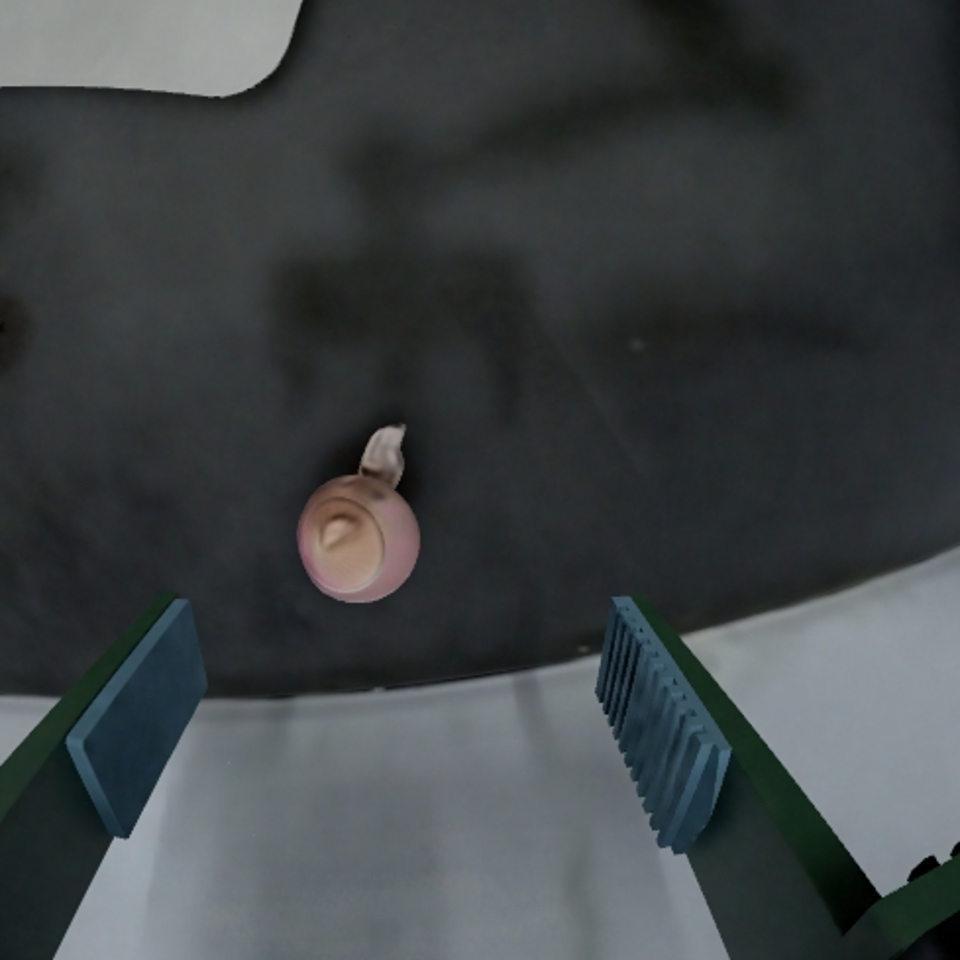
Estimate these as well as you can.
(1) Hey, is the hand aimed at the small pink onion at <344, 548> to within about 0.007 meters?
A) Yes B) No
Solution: B
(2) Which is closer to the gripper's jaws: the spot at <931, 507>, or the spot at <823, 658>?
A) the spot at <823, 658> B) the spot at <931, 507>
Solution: A
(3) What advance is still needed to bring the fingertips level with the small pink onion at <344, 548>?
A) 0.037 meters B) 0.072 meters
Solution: A
